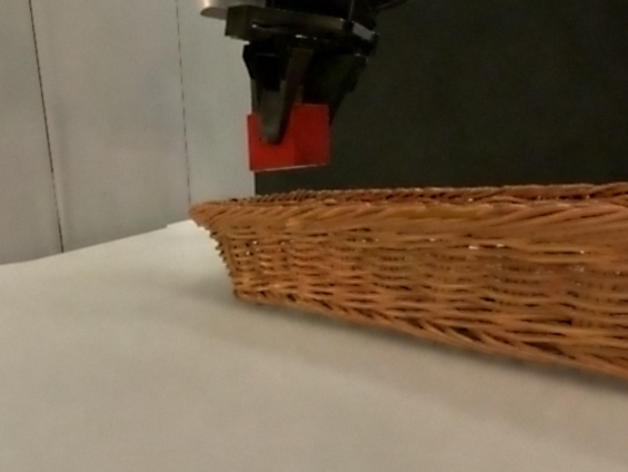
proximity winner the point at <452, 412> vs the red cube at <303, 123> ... the point at <452, 412>
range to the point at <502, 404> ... 18.5 centimeters
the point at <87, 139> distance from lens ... 62.8 centimeters
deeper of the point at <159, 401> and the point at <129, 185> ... the point at <129, 185>
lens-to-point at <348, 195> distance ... 42.4 centimeters
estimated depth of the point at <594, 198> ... 34.6 centimeters
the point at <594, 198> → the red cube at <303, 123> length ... 19.0 centimeters
